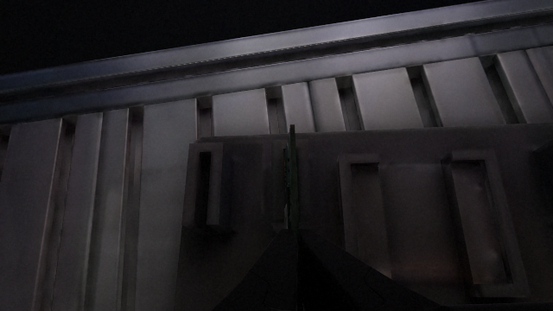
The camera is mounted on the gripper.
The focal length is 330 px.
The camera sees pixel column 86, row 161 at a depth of eighteen centimetres.
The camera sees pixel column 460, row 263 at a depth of fourteen centimetres.
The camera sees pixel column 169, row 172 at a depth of eighteen centimetres.
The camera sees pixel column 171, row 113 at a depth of nineteen centimetres.
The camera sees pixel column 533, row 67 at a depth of eighteen centimetres.
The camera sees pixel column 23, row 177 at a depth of eighteen centimetres.
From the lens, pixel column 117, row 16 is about one hundred thirty-six centimetres away.
